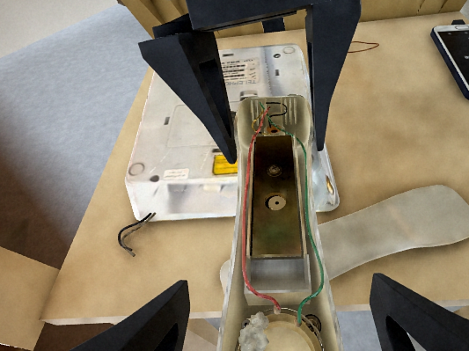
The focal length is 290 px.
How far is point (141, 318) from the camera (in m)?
0.077
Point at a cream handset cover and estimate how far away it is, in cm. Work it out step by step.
Position in the image: (418, 207)
Opposite edges: (388, 198), (404, 249)
Span in pixels = sqrt((404 - 388)^2 + (249 - 198)^2) = 53 px
True span: about 4.1 cm
Distance = focal length * true span / span in pixels = 290 * 4.1 / 53 = 22.4 cm
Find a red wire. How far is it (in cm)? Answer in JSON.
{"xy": [248, 164], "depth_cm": 15.7}
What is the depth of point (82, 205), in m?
0.786
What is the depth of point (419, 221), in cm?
21.4
